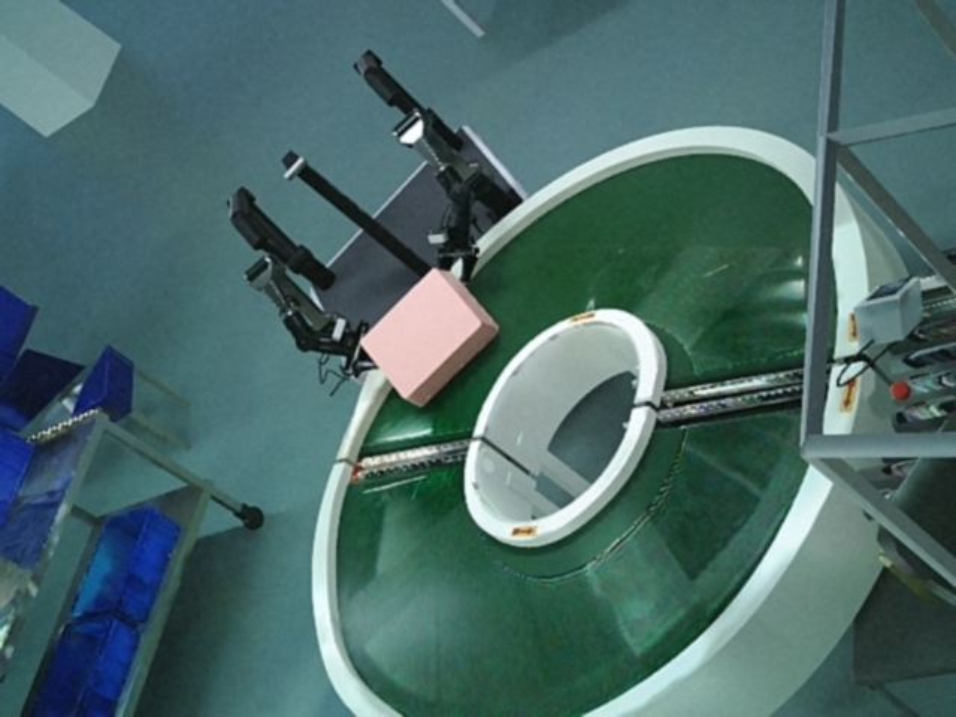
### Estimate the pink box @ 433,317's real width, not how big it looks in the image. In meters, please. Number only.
0.3

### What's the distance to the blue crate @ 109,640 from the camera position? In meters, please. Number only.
5.0

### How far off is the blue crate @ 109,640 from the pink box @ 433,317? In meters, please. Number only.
2.0

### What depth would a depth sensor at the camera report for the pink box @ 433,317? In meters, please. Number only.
3.8

